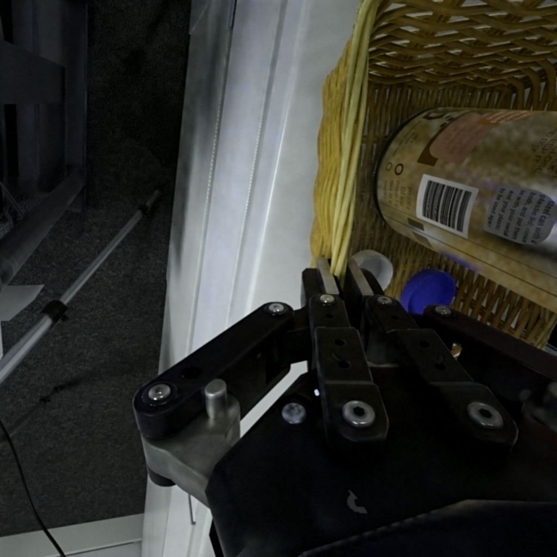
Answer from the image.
**Question:** Is the gap between the camera and point (33, 490) smaller than 300 cm? Answer yes or no.
**Answer:** Yes

**Question:** Which of point (447, 460) and point (481, 352) is the camera farther from?
**Answer:** Point (481, 352)

**Question:** How far does point (526, 81) lie from the point of view of this shot?
**Answer:** 20.2 cm

**Question:** Report the depth value at point (186, 407).
**Answer:** 8.4 cm

**Question:** Check: point (306, 257) nearer than 10 cm to camera? Answer yes or no.
**Answer:** No

**Question:** Please give distance of point (444, 459) from point (481, 352).
**Answer:** 4.7 cm

**Question:** From where this photo was taken, how far away is point (444, 459)?
**Answer:** 7.3 cm

